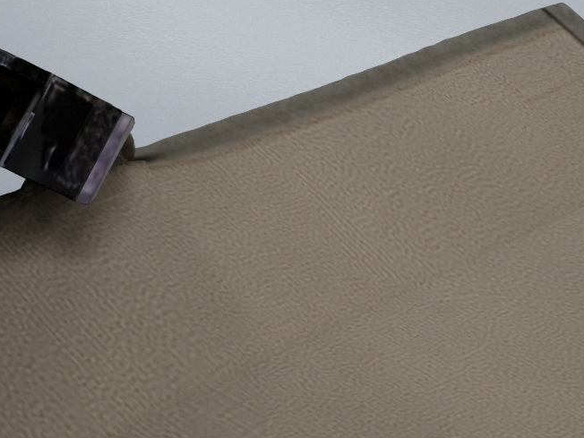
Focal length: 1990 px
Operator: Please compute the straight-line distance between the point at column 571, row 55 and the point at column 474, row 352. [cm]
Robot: approx. 20.2 cm
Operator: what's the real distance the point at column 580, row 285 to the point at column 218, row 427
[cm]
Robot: approx. 15.5 cm
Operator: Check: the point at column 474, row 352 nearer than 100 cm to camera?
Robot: yes
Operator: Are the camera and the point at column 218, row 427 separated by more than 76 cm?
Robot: no
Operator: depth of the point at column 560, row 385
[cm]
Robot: approx. 56.4 cm
